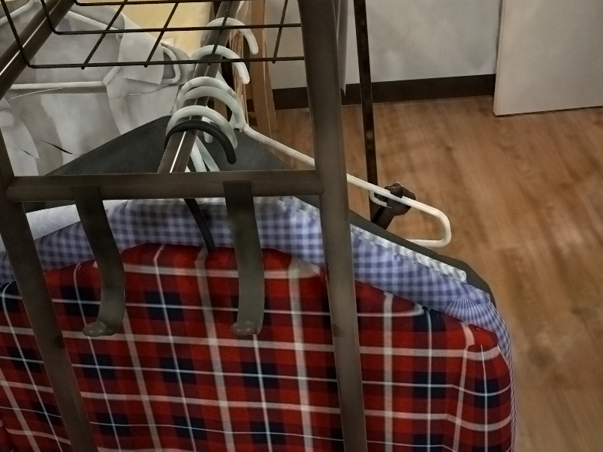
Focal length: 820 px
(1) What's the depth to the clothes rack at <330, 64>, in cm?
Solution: It's roughly 45.4 centimetres from the lens.
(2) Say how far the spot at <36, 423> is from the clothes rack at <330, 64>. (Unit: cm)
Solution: Approximately 49.0 centimetres.
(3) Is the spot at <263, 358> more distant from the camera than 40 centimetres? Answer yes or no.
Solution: yes
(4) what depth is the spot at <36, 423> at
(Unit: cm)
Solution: 76.3 centimetres from the camera.
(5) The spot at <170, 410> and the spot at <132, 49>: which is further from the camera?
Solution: The spot at <132, 49> is deeper.
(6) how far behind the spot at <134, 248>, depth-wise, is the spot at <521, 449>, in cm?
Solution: Depth difference is 145.5 centimetres.
